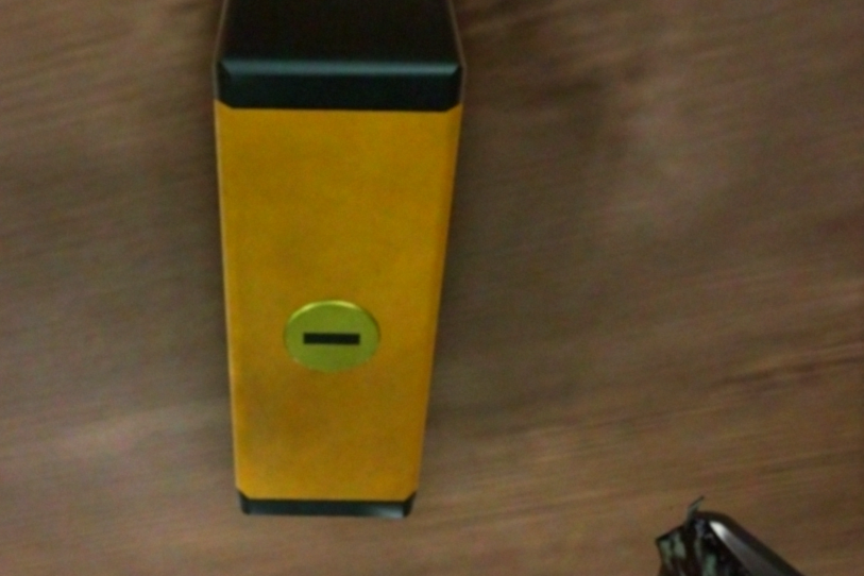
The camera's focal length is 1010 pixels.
the spot at 797,212 left/right of gripper: right
the spot at 654,277 or the orange rectangular block nearest fingertips: the orange rectangular block
the spot at 276,123 horizontal offset from tool tip: left: 0.4 cm
